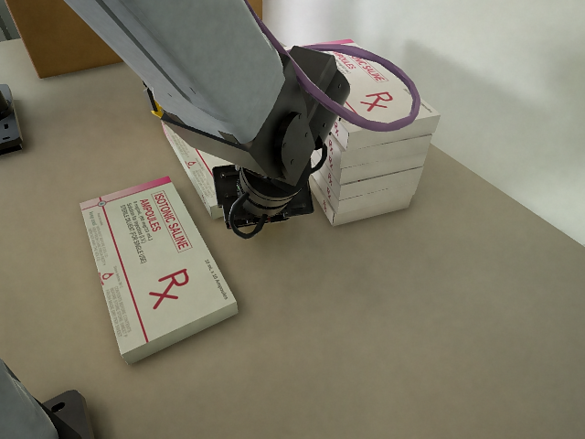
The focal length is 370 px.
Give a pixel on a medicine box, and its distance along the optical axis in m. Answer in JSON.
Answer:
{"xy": [352, 205], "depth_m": 0.461}

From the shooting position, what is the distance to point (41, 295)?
1.315 feet

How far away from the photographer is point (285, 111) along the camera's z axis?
0.231 metres

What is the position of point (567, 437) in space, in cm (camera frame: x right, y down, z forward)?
(23.3, 18.5, 31.8)

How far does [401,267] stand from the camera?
1.437 ft

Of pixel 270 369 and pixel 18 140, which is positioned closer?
pixel 270 369

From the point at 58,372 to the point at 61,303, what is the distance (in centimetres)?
7.8

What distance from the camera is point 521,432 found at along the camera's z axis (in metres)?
0.320

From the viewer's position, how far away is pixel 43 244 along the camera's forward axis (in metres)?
0.449

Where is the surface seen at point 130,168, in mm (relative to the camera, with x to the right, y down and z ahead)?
(-239, -75, 552)

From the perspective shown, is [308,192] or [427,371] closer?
[427,371]

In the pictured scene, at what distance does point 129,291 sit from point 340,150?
10.34 inches

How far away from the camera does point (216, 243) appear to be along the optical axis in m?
0.456

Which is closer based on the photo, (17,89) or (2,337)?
(2,337)

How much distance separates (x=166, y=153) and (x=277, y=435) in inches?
16.91

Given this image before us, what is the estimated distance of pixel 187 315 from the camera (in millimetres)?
362

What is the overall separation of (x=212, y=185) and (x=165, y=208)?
0.219 ft

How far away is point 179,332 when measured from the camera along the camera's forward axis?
35.8 cm
